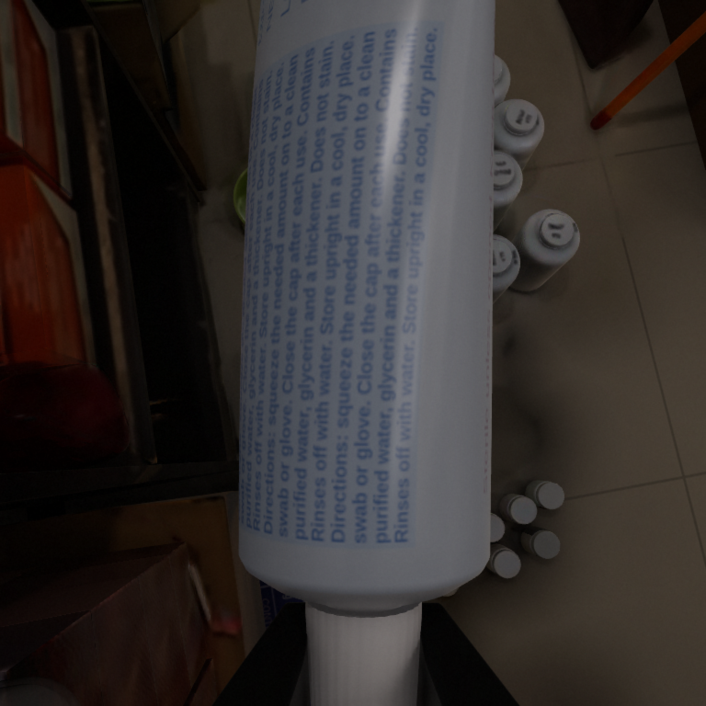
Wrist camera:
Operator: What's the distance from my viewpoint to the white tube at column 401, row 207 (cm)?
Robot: ~8.4 cm
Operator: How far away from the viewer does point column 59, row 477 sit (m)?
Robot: ~0.438 m
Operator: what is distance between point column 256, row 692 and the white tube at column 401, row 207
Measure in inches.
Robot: ~2.5 in
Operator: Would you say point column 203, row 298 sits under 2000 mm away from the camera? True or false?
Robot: true
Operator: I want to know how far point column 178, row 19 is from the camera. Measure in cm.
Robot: ~85.4 cm
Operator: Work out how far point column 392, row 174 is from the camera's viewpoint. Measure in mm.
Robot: ~84 mm
